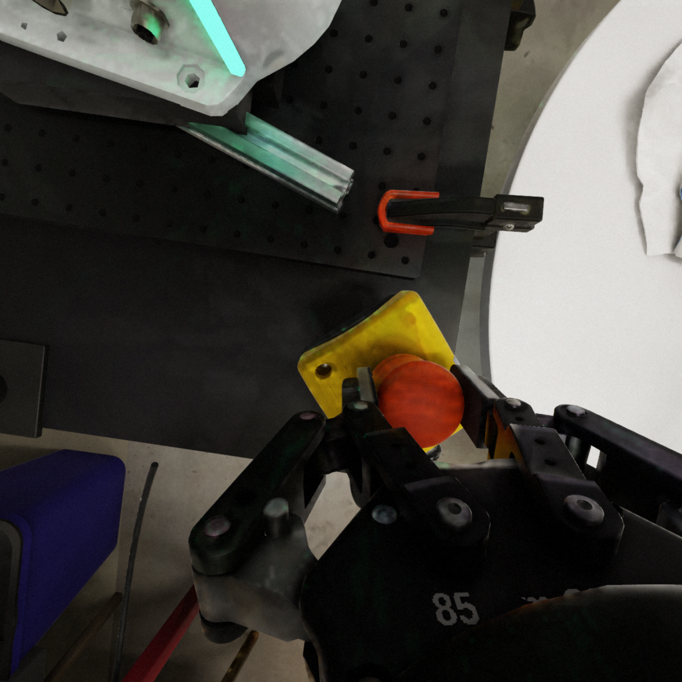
### Find the real distance, not the image one, between pixel 463,397 and pixel 110,550. Use cm. Answer in a sentence.
The Euclidean distance from pixel 463,397 to pixel 110,550 measures 130.7 cm.

### What's the distance to pixel 38,447 from the camera position, in cm? Answer in a sentence.
The camera sees pixel 38,447 at a depth of 106.7 cm.

### please estimate depth for pixel 141,664
Use cm. Answer in a sentence.
The range from the camera to pixel 141,664 is 78.0 cm.

### Distance of pixel 110,550 from camera < 50 cm?
no

